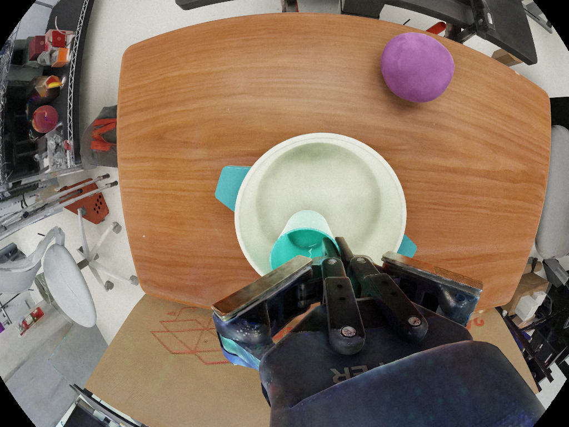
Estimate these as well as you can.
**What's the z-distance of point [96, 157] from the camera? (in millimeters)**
Estimated at 828 millimeters.

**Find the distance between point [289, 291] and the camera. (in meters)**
Roughly 0.113 meters from the viewpoint.

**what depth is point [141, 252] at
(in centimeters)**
Somewhere near 25.2 centimeters.

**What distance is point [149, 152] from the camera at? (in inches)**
Somewhere near 8.4 inches.

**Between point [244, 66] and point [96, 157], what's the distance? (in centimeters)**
About 112.1 centimeters.

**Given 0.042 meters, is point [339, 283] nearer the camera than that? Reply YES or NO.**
NO

